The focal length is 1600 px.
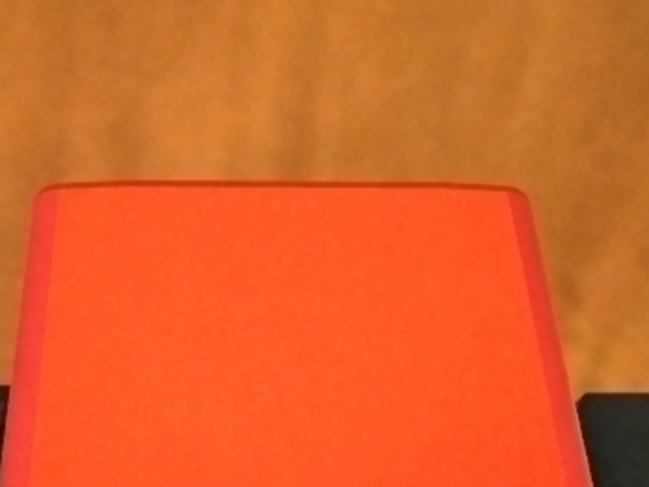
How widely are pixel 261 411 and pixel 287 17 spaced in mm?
85

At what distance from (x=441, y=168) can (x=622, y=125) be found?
19mm

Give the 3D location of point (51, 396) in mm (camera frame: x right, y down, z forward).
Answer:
(-14, 8, 80)

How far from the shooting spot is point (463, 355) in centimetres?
8.3

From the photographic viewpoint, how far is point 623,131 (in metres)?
0.172

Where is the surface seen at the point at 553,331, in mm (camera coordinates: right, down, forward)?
(12, 5, 86)

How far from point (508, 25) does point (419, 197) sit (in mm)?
73

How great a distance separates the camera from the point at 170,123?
167 mm

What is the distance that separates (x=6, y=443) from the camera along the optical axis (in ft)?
0.257

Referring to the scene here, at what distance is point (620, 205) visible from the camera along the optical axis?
17.9 centimetres

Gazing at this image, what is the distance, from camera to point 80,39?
159 millimetres

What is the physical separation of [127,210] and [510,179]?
0.091 metres

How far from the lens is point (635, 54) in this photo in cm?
16.5

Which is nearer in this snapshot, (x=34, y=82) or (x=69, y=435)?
(x=69, y=435)

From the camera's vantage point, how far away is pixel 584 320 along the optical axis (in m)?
0.191

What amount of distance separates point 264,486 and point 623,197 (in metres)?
0.110

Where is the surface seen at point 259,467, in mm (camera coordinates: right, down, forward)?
(-3, 11, 77)

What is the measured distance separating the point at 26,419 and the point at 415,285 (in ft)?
0.073

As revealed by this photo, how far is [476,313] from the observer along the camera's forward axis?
0.086 metres
